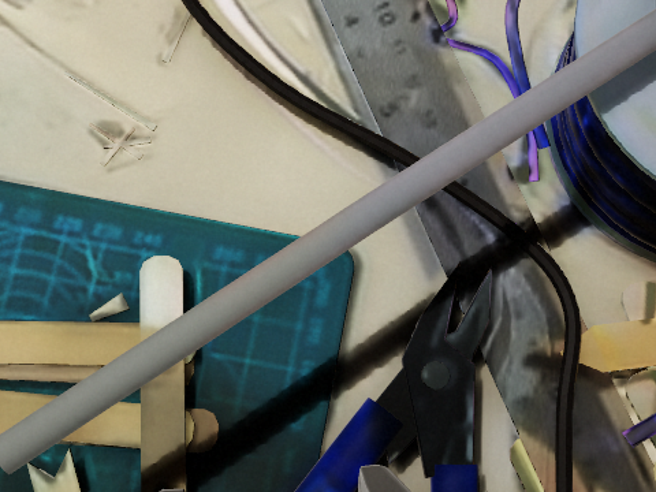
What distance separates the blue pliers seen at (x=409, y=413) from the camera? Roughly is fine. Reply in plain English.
The blue pliers seen at (x=409, y=413) lie at roughly 23cm from the camera.
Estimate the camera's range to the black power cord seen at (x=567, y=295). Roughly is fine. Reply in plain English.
The camera depth at the black power cord seen at (x=567, y=295) is 23cm.
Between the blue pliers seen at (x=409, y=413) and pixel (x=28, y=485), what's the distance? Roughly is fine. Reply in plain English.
Measured point to point, the blue pliers seen at (x=409, y=413) and pixel (x=28, y=485) are 9cm apart.
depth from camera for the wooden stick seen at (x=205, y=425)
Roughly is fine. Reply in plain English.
Seen from the camera, the wooden stick seen at (x=205, y=425) lies at a depth of 23cm.
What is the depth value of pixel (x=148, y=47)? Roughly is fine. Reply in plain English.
The camera depth at pixel (x=148, y=47) is 26cm.
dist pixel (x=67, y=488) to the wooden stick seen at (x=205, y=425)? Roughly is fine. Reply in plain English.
The Euclidean distance from pixel (x=67, y=488) to the wooden stick seen at (x=205, y=425) measures 3cm.
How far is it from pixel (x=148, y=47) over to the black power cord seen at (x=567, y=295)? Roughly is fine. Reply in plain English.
The vector from pixel (x=148, y=47) to the black power cord seen at (x=567, y=295) has a length of 12cm.
